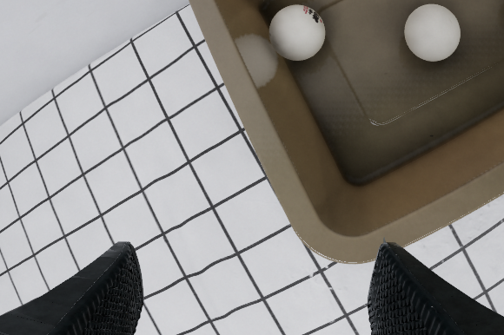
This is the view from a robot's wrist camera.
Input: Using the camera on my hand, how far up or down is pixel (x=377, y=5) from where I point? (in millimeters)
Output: 75 mm up.
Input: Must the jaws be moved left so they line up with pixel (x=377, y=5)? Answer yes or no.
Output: No.
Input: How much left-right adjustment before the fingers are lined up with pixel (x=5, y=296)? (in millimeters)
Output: 260 mm left.
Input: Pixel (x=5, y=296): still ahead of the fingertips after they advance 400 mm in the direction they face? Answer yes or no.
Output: No.
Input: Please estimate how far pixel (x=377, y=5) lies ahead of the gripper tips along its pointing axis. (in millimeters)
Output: 207 mm.
